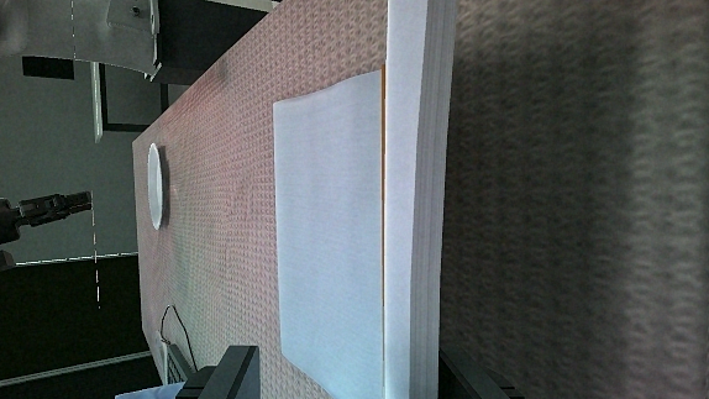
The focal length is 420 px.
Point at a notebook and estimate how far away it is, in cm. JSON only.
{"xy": [355, 248], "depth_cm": 25.4}
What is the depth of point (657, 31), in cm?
12.2
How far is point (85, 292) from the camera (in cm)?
175.6
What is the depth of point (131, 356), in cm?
163.8
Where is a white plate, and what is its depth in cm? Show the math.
Location: (155, 169)
Edge pixels: (157, 148), (157, 229)
Size in pixels = 229 - 148 = 81 px
Physical size ~ 16.3 cm
Distance from the camera = focal length * physical size / size in pixels = 420 * 16.3 / 81 = 84.5 cm
